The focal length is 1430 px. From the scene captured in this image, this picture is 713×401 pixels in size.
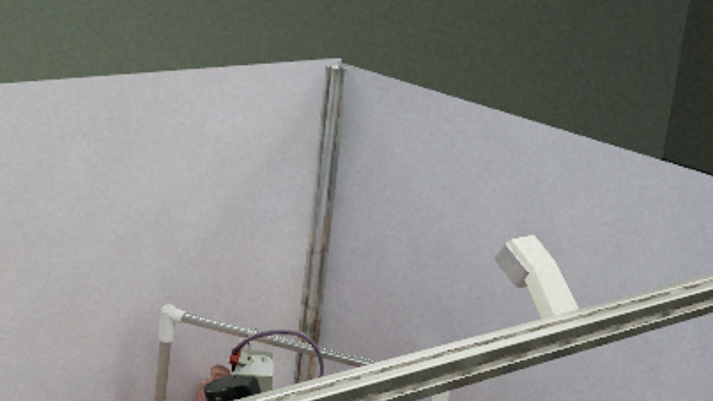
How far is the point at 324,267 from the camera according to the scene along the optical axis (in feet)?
8.487

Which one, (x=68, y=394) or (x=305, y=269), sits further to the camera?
(x=305, y=269)

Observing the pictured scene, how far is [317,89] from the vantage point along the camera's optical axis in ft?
8.176

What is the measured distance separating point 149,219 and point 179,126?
16.1cm

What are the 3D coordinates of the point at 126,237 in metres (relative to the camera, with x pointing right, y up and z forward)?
(-0.371, -0.060, 2.295)

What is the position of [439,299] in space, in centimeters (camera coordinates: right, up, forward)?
(13.8, -16.5, 238.4)

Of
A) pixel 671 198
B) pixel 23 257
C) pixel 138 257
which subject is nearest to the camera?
pixel 671 198

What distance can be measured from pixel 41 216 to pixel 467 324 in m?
0.708

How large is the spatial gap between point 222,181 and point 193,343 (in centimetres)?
29.1

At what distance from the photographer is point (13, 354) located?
2.206 metres

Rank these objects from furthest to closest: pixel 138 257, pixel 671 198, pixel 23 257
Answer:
1. pixel 138 257
2. pixel 23 257
3. pixel 671 198

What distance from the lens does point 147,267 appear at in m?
2.342

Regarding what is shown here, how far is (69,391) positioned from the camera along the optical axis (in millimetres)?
2302

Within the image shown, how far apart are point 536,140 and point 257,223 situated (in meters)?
0.549

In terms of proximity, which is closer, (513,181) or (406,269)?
(513,181)

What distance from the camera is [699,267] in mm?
1996

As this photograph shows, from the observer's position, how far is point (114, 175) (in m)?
2.245

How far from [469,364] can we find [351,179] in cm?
128.5

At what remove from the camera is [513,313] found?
226.3cm

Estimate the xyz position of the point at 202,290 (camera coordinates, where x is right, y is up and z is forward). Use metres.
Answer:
(-0.264, -0.154, 2.438)

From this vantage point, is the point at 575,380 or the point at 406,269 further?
the point at 406,269

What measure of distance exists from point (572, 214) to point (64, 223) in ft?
2.550

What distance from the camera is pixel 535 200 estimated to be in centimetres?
220.4
